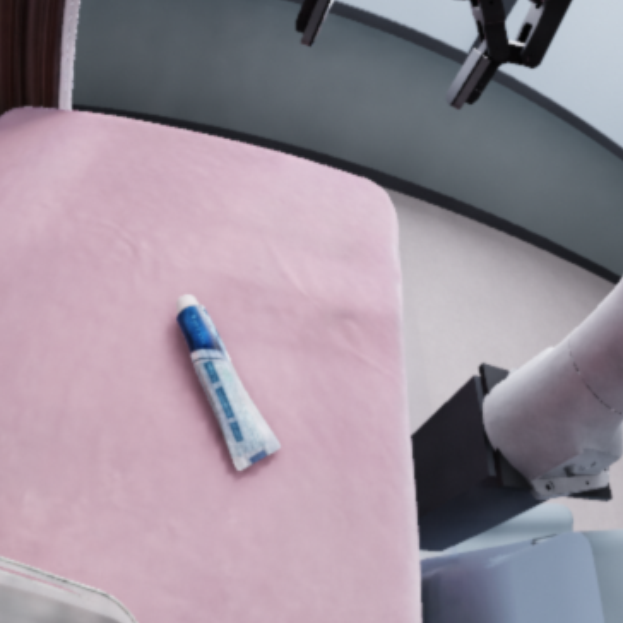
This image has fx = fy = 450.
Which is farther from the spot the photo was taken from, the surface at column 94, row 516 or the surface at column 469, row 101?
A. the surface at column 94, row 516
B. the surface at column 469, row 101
A. the surface at column 94, row 516
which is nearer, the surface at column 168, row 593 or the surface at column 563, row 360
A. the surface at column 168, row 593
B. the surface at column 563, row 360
A. the surface at column 168, row 593
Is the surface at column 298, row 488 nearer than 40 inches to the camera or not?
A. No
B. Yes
B. Yes
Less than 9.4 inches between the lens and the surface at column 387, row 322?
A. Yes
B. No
B. No
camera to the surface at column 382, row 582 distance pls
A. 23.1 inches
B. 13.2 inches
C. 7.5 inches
B. 13.2 inches
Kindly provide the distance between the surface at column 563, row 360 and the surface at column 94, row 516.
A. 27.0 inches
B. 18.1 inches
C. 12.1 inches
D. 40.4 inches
B. 18.1 inches
